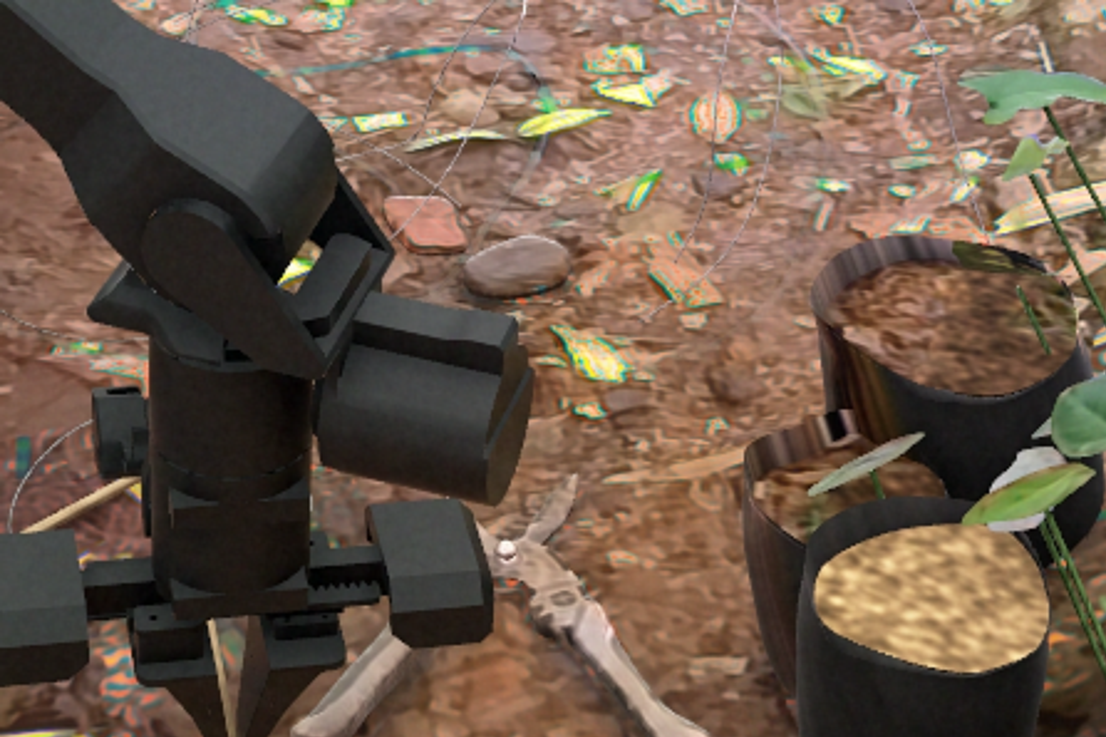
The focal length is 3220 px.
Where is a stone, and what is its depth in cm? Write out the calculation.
Location: (524, 279)
Edges: (463, 282), (567, 256)
Span in the image = √((567 - 463)² + (282 - 256)²) = 107 px
Actual span ≈ 5.4 cm
Distance from the camera = focal length × actual span / span in the image = 3220 × 5.4 / 107 = 162.5 cm
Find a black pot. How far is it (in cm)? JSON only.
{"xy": [893, 701], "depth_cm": 121.3}
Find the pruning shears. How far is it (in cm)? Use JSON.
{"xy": [586, 631], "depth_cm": 133.7}
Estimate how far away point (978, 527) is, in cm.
127.6
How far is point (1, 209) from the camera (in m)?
1.578
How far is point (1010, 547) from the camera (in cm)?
126.7
